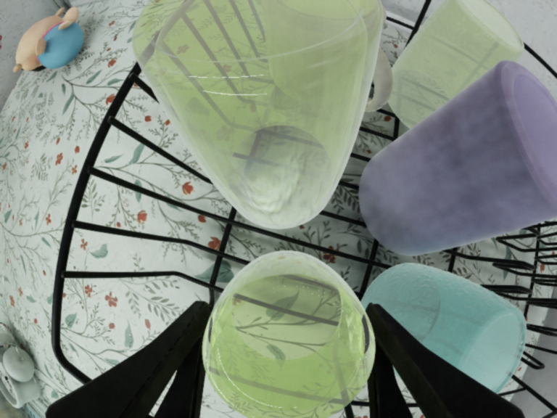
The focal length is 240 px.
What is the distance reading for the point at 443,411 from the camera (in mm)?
33

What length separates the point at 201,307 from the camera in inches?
3.57

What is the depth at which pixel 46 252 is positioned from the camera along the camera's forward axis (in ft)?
0.66

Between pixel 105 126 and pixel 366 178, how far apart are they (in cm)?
15.9

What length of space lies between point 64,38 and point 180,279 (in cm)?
40.9

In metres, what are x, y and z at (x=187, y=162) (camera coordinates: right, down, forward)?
(-0.084, -0.043, 0.209)

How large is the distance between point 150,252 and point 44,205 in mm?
193

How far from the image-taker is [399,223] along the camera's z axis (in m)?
0.12

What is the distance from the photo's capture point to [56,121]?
0.23m

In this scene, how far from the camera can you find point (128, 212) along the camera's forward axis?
20.4 cm

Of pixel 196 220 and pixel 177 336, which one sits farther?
pixel 196 220

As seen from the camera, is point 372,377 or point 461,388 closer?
point 461,388

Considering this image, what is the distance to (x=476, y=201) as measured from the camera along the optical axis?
69mm

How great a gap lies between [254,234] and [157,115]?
0.531 ft

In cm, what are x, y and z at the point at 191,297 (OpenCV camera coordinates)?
(-7.6, 7.7, 19.1)

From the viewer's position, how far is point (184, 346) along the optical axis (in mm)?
68

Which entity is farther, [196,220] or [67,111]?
[67,111]
